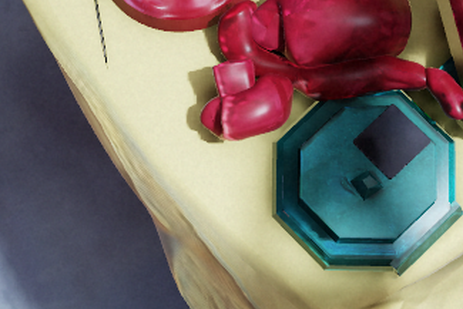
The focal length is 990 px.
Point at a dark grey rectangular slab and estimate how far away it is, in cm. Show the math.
Location: (391, 133)
Endpoints: (371, 162), (411, 121)
Size in the image = sqrt((411 - 371)**2 + (162 - 121)**2) = 57 px
True size ~ 4.2 cm
Distance from the camera = focal length * true size / size in the image = 990 * 4.2 / 57 = 72.9 cm
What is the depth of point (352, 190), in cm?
73.1
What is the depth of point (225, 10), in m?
0.794
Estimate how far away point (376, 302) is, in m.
0.771
